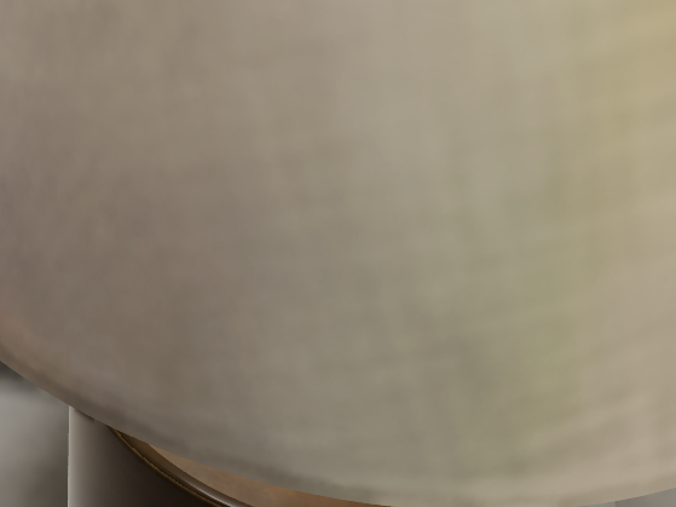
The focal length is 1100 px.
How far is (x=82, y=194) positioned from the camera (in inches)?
6.80

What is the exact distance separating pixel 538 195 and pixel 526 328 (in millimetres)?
23

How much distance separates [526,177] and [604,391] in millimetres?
44

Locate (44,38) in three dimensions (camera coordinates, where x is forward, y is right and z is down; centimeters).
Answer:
(16.6, -4.4, -3.2)

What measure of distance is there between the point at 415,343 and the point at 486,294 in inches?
0.53

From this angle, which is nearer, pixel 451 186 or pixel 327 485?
pixel 451 186

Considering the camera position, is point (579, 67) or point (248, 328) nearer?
point (579, 67)

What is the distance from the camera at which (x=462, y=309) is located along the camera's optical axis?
165mm

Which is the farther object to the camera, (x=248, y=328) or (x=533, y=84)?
(x=248, y=328)

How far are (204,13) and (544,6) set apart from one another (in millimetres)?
45

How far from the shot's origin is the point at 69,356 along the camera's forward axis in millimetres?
187

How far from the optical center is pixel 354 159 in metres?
0.154

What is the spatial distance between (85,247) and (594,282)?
0.080 meters

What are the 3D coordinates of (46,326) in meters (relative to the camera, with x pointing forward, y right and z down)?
(0.188, -0.050, 0.012)

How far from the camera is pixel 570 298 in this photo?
0.166m

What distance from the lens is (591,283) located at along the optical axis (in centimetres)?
16.5

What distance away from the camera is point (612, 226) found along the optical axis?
16.0 cm

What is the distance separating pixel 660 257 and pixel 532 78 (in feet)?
0.125

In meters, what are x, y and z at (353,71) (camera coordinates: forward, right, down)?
(0.148, 0.002, -0.024)

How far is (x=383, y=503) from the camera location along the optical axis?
185 mm

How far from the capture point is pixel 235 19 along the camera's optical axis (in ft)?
0.491
